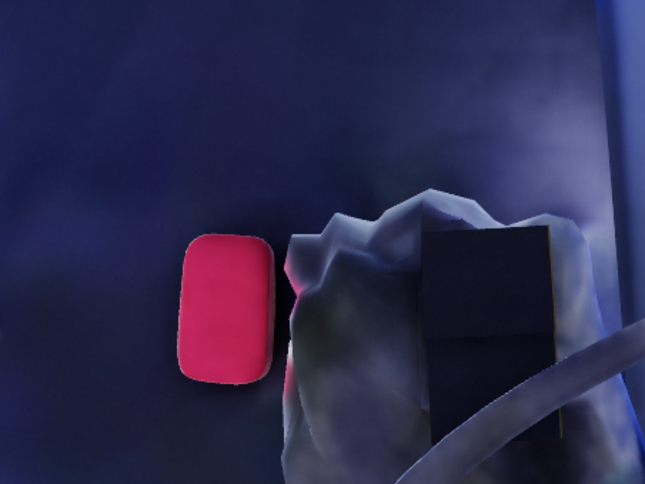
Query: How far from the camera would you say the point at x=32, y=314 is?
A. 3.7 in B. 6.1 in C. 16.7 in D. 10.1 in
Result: D.
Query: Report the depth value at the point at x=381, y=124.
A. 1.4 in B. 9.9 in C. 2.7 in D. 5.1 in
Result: B.
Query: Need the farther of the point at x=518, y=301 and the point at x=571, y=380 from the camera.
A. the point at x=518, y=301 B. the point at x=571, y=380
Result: A.
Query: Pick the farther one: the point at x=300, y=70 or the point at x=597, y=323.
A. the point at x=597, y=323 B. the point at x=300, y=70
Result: B.
